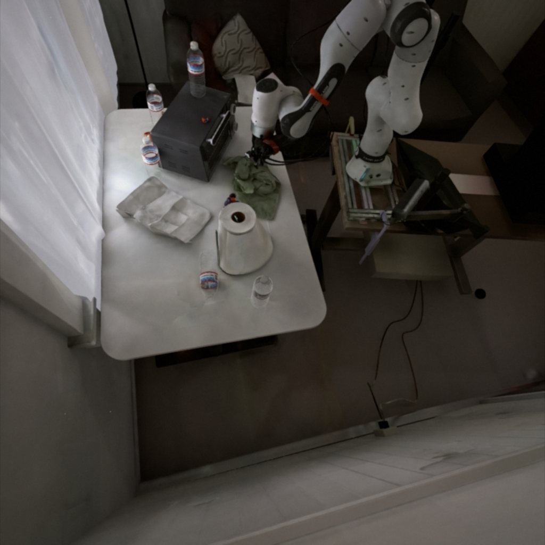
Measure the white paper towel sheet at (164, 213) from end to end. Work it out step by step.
Physical size ≈ 29.5 cm
Opposite edges: (131, 192), (196, 234)
Size in the image = √((196 − 131)² + (234 − 192)²) = 77 px
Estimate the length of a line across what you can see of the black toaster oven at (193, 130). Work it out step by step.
Physical size ≈ 39.8 cm
Opposite edges: (171, 171), (216, 90)
Size in the image = √((216 − 171)² + (171 − 90)²) = 93 px
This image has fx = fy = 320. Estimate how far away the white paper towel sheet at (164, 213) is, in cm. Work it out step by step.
Distance from the camera = focal length × physical size / size in the image = 320 × 29.5 / 77 = 122.6 cm
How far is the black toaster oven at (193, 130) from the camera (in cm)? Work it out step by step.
Distance from the camera = focal length × physical size / size in the image = 320 × 39.8 / 93 = 136.9 cm
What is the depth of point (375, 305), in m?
2.07
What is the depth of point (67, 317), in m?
0.92
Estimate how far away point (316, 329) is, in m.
1.95
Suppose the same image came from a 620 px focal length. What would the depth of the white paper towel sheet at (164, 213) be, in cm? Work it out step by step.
Distance from the camera = focal length × physical size / size in the image = 620 × 29.5 / 77 = 237.5 cm
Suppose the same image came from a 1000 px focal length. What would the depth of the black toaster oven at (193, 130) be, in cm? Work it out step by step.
Distance from the camera = focal length × physical size / size in the image = 1000 × 39.8 / 93 = 428.0 cm
